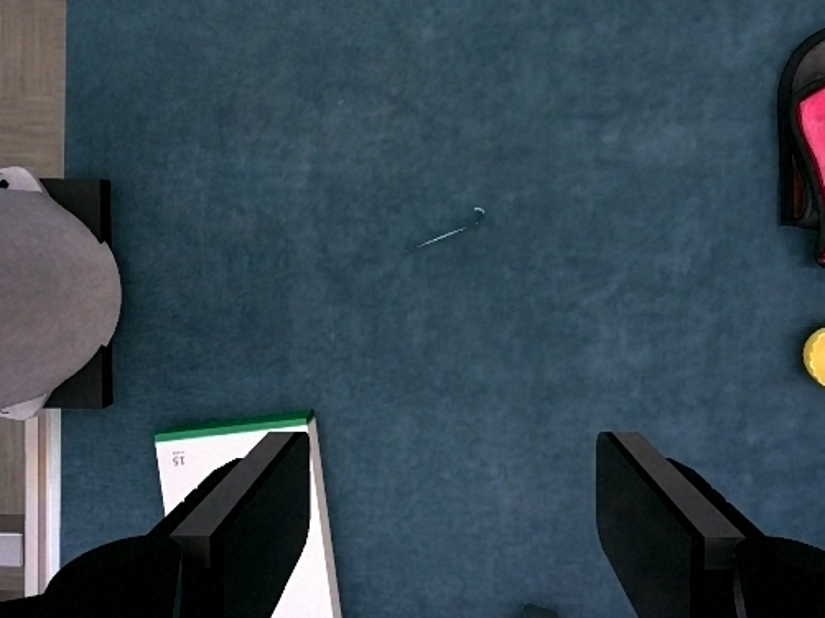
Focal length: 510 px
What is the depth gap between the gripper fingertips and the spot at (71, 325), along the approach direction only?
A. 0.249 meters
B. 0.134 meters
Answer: A.
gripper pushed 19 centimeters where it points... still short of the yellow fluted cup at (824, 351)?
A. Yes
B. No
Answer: A.
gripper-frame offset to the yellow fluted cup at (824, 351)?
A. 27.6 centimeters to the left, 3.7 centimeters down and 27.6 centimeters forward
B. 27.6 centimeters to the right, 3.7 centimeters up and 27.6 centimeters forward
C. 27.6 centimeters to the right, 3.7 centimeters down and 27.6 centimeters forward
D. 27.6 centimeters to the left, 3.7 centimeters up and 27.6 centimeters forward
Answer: C.
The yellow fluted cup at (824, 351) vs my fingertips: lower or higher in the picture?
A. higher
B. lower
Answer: A.
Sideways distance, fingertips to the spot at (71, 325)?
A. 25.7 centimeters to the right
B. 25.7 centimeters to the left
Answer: B.
